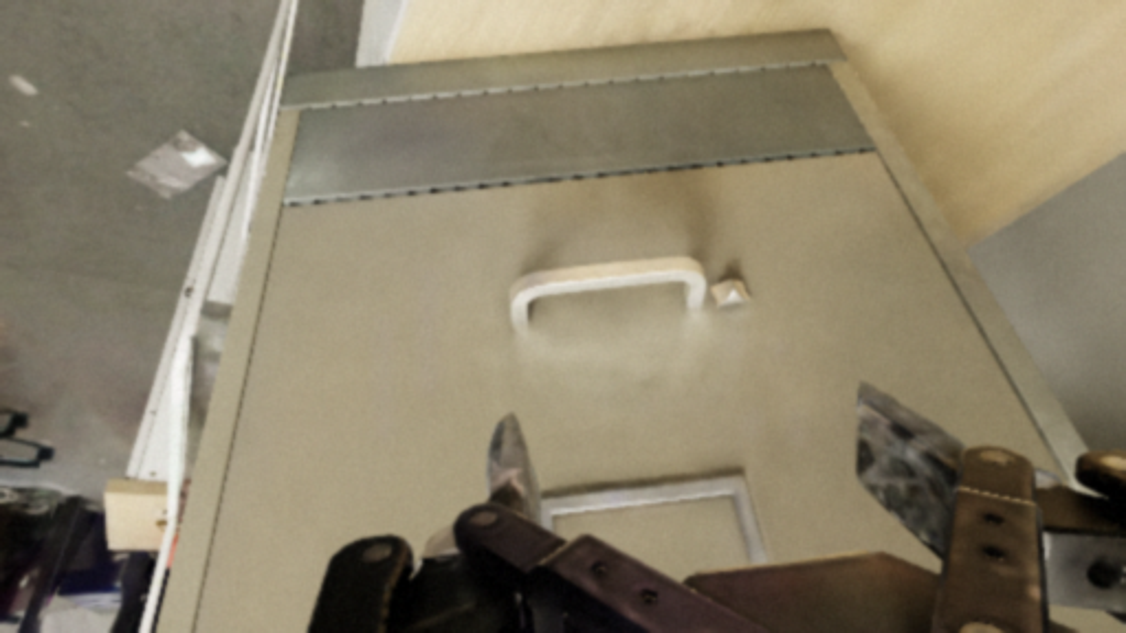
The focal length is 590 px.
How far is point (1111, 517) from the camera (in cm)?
10.2
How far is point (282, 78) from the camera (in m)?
1.35
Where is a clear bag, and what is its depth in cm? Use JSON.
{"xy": [188, 157], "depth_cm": 151.7}
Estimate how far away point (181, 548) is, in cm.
23.7
